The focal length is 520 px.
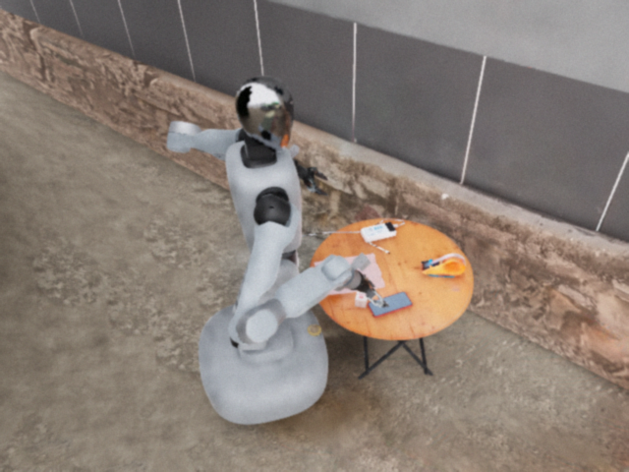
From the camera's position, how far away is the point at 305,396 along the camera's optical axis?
2.198 metres

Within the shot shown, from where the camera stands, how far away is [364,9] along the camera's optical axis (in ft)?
7.596

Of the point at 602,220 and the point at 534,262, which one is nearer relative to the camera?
the point at 602,220

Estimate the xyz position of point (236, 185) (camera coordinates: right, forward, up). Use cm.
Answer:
(-24.0, 160.7, 15.6)

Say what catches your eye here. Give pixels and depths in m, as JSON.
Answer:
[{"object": "white power bank", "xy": [390, 228], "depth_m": 2.346}, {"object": "orange tape dispenser", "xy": [443, 269], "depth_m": 2.137}]

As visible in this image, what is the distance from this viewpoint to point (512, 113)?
2136mm

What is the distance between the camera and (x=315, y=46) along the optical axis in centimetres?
258.5

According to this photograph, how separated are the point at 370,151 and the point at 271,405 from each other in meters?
1.359

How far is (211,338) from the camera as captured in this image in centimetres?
233.2

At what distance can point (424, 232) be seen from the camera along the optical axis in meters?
2.363

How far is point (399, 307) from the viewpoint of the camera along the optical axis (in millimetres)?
2041

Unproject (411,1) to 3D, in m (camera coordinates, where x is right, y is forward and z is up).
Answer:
(0.398, 2.151, 0.964)

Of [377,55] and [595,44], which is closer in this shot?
[595,44]

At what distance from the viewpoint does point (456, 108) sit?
2.286 metres

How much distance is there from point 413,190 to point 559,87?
826 millimetres

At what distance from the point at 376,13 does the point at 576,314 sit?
5.246 ft

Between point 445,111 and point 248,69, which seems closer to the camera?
point 445,111

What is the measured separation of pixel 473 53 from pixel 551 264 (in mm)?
960
